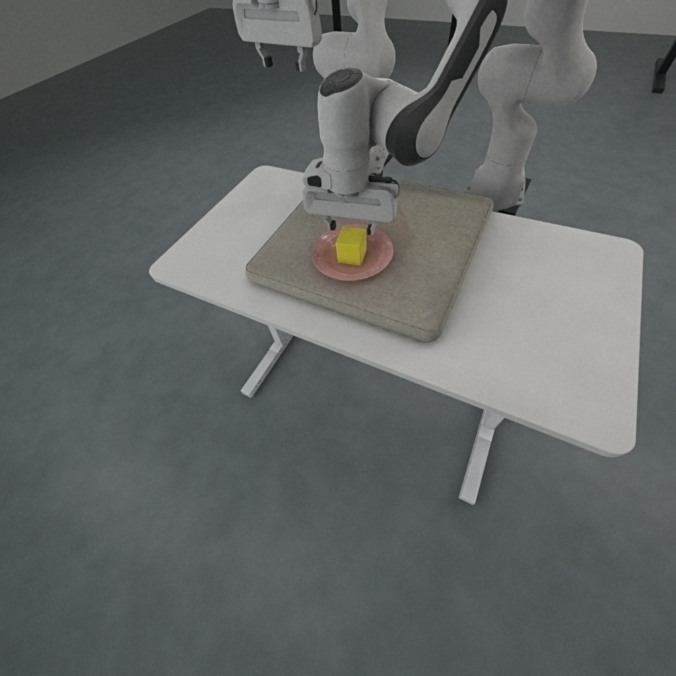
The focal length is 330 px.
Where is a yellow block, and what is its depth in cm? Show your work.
Location: (352, 255)
Opposite edges: (349, 264), (353, 227)
Size in pixels = sqrt((353 - 349)^2 + (264 - 227)^2) = 37 px
Physical size: about 8.5 cm
Depth = focal length * physical size / size in pixels = 330 * 8.5 / 37 = 75.8 cm
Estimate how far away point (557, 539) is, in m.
1.11
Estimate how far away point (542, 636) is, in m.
0.98
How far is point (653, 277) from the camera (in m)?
1.67
